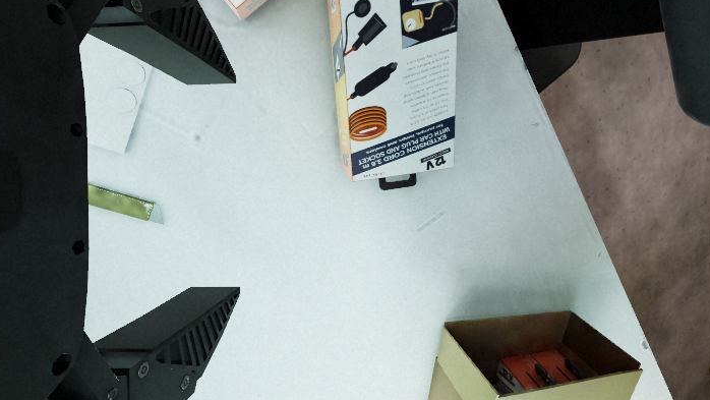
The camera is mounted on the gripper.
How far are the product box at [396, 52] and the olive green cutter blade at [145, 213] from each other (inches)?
10.3 in
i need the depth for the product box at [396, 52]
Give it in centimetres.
26.0 cm
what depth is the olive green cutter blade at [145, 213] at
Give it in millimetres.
302 mm
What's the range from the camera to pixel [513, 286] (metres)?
0.450 m
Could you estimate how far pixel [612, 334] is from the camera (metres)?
0.542 m
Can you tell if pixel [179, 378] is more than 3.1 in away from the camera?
yes
